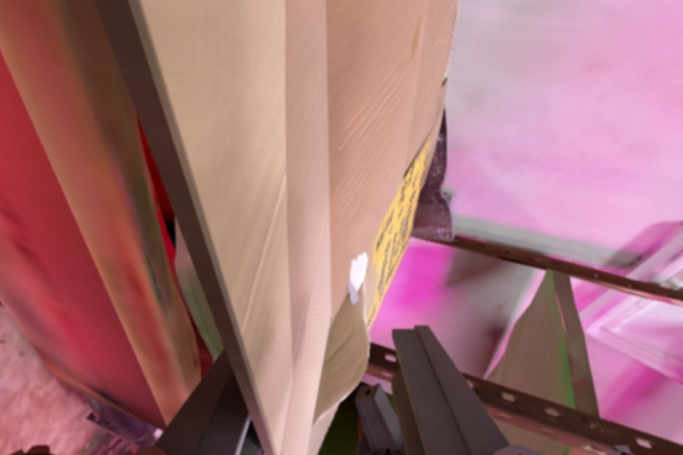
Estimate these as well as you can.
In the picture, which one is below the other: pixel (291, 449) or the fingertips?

In the picture, pixel (291, 449) is below the fingertips.

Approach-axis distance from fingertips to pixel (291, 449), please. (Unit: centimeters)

It's 0.7 cm.

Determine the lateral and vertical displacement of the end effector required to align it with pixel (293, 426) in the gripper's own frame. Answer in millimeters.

It's 15 mm to the left and 31 mm down in the gripper's frame.

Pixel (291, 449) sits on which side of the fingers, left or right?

Should be left.

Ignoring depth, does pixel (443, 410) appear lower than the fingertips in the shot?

Yes.

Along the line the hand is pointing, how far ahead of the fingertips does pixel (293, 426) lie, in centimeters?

0.8 cm from the fingertips.

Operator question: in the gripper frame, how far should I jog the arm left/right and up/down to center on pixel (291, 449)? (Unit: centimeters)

The sideways and vertical offset from the gripper's axis to pixel (291, 449) is 1.6 cm to the left and 3.9 cm down.

